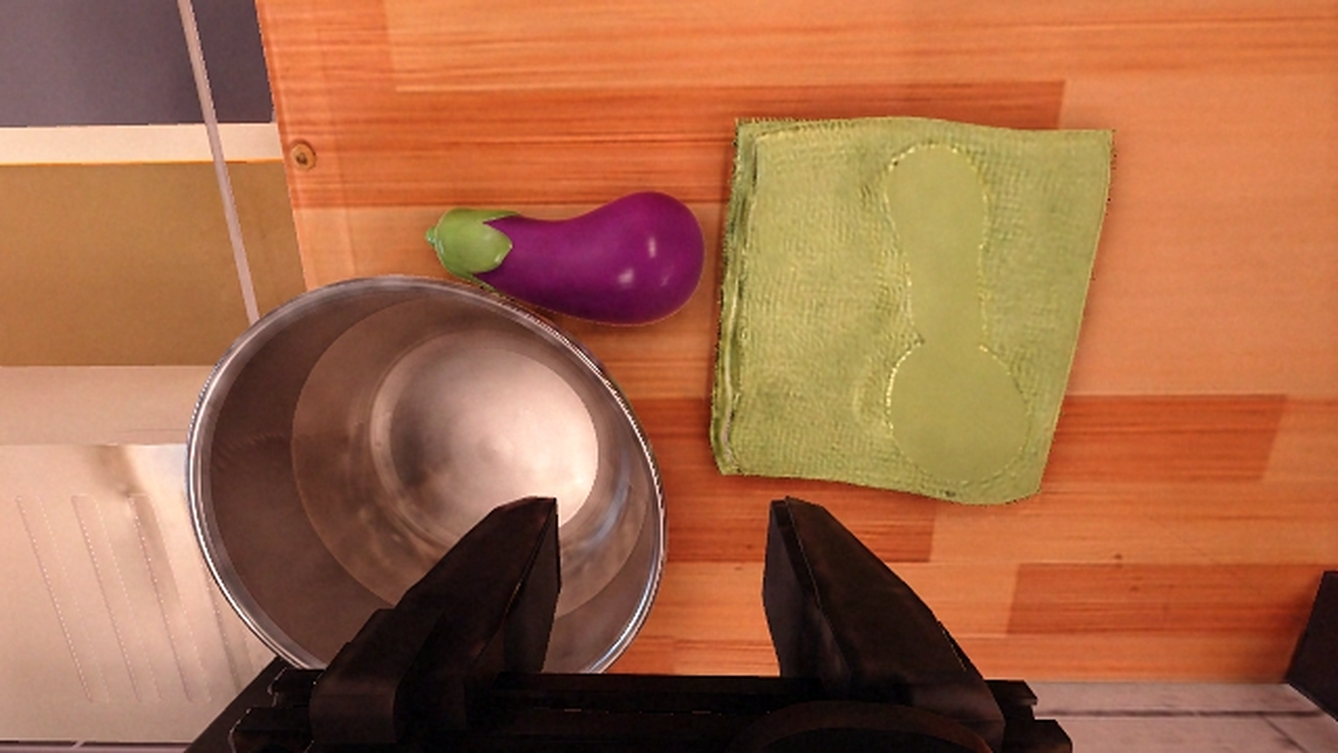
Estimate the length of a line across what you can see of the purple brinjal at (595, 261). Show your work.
Real size ≈ 7.3 cm
Endpoints: (453, 275), (704, 252)
Size in pixels = sqrt((704 - 453)^2 + (275 - 252)^2) = 252 px
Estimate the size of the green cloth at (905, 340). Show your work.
Real size ≈ 10.7 cm
Endpoints: (892, 491), (926, 117)
Size in pixels = sqrt((926 - 892)^2 + (491 - 117)^2) = 376 px
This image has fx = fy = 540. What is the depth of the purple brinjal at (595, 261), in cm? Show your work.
Distance from the camera = focal length * real size / size in pixels = 540 * 7.3 / 252 = 15.6 cm
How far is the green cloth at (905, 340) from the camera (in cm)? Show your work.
Distance from the camera = focal length * real size / size in pixels = 540 * 10.7 / 376 = 15.4 cm
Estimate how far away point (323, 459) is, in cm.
16.8
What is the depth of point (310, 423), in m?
0.162
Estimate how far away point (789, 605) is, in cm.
8.6
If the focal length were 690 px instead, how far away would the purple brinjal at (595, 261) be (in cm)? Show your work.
Distance from the camera = focal length * real size / size in pixels = 690 * 7.3 / 252 = 20.0 cm
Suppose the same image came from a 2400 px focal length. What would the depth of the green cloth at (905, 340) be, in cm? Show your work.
Distance from the camera = focal length * real size / size in pixels = 2400 * 10.7 / 376 = 68.3 cm
